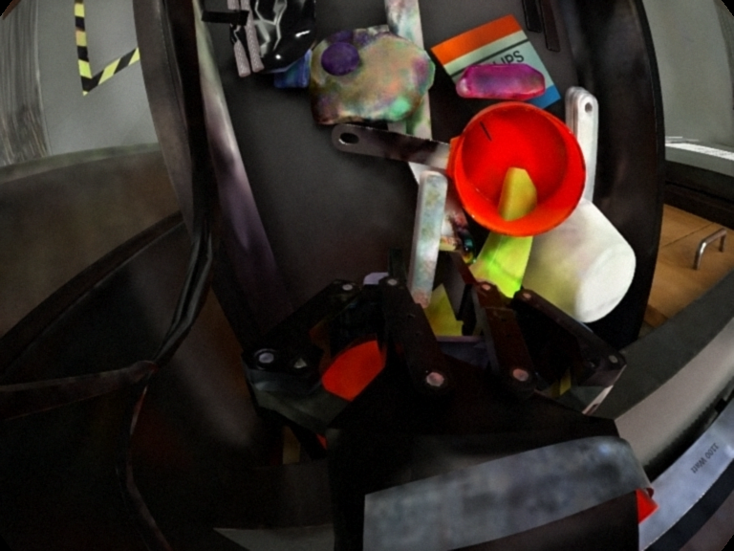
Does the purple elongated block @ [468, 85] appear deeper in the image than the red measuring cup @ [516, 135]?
no
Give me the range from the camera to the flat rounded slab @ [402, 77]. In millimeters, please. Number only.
136
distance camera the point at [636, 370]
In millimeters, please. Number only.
126
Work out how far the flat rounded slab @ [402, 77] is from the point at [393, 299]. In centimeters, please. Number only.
11.3
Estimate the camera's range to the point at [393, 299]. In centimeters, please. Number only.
11.5
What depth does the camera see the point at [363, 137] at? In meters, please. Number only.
0.161
